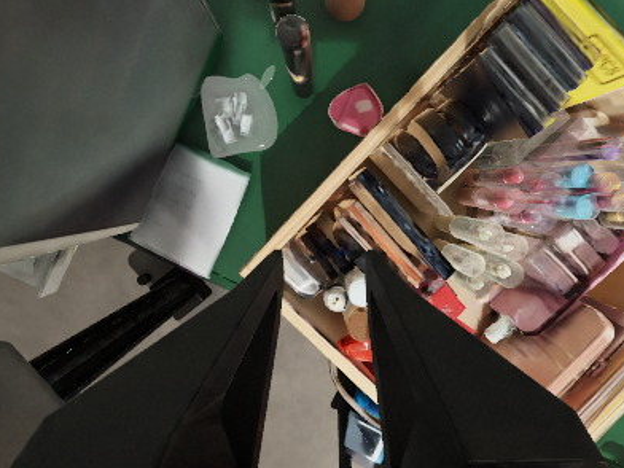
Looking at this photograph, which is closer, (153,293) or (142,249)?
(142,249)

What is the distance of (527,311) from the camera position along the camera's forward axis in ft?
0.799

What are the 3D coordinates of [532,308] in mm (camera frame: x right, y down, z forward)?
(180, 58, 242)

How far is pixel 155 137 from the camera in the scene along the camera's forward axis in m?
0.250

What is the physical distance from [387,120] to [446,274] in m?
0.105

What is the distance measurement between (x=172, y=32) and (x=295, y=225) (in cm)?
15.4

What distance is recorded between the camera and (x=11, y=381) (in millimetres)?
474

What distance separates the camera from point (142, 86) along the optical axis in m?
0.207

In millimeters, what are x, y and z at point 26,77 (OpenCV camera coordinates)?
(-123, -70, 142)

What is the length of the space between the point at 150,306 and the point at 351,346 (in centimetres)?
89.6

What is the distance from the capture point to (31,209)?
18.4 cm

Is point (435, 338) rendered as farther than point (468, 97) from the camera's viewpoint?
No

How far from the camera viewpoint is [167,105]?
24.2 centimetres

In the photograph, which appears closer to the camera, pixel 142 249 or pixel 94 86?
pixel 94 86

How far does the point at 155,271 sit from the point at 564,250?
129.5cm

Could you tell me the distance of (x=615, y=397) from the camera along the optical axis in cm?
20.8

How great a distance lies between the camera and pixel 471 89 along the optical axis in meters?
0.185
